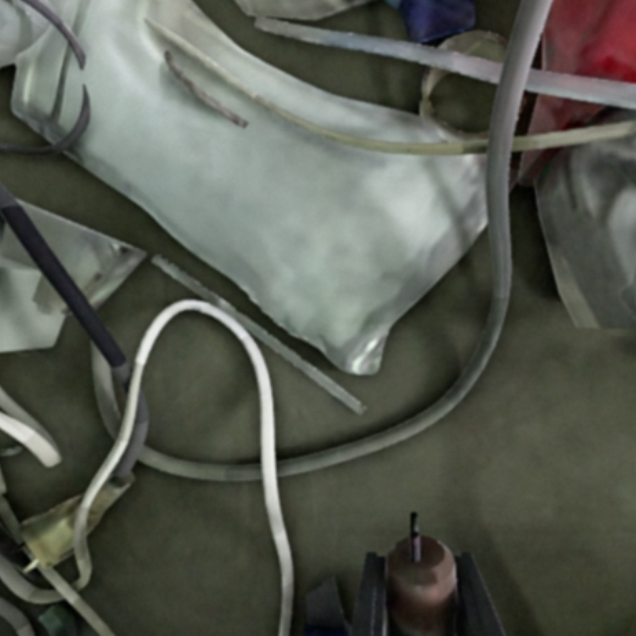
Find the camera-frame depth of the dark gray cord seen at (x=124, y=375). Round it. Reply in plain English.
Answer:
The dark gray cord seen at (x=124, y=375) sits about 17 cm away.
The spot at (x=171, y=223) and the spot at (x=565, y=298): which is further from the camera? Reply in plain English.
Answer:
The spot at (x=171, y=223).
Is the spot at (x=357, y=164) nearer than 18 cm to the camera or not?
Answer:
yes
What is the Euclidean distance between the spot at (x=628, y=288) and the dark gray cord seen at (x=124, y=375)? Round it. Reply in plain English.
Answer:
Best guess: 20 cm.
